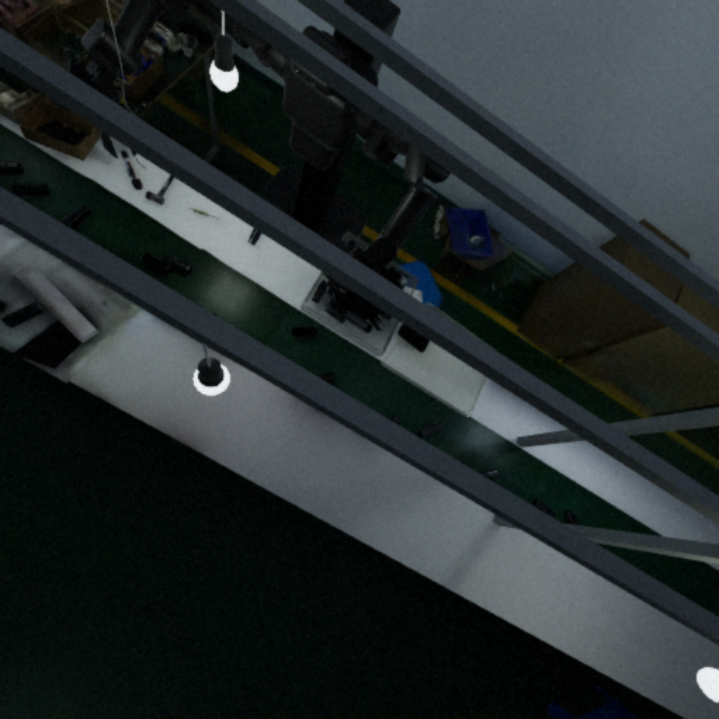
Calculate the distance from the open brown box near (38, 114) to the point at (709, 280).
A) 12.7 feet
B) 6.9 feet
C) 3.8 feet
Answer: B
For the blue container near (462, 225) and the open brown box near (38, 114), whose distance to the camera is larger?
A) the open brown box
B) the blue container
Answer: B
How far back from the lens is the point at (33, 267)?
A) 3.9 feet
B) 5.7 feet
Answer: A
